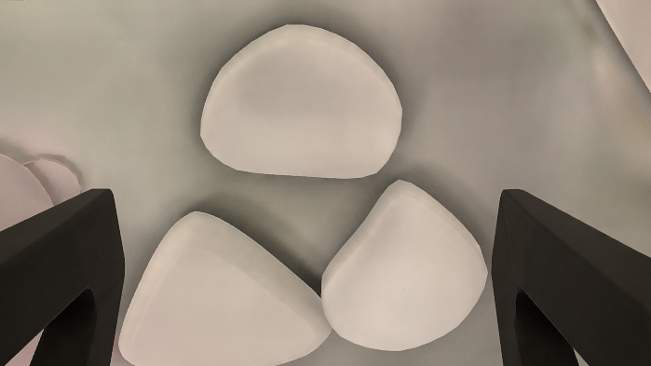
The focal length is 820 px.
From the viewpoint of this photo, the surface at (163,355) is 16 centimeters away.
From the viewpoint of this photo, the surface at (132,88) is 14 centimeters away.
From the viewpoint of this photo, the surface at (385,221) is 15 centimeters away.
